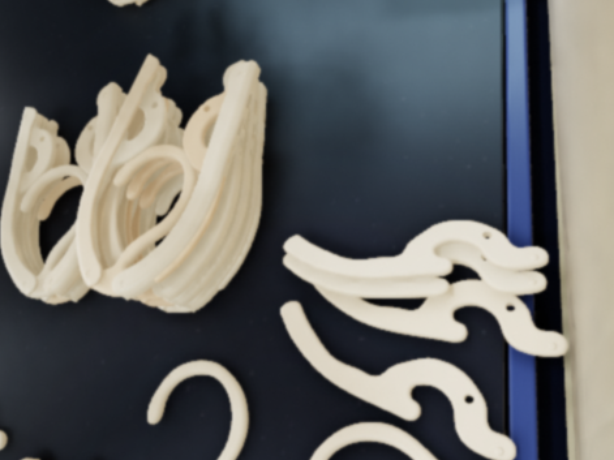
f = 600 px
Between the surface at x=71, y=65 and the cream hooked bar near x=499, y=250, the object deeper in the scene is the surface at x=71, y=65.
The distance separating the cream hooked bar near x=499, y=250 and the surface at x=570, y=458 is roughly 3.3 inches.
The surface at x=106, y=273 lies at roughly 10.6 inches from the camera.
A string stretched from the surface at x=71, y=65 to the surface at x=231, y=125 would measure 7.2 inches.
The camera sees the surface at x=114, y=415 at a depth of 11.1 inches.
